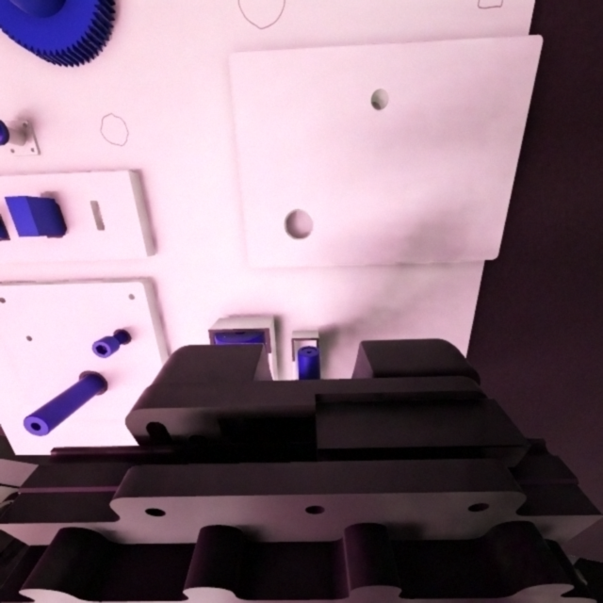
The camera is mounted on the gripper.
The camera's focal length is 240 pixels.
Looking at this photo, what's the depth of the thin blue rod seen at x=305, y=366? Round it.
6 inches.
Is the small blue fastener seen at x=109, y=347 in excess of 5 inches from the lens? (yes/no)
Yes.
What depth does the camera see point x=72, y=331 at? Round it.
7 inches.
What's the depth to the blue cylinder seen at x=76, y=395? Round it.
6 inches.
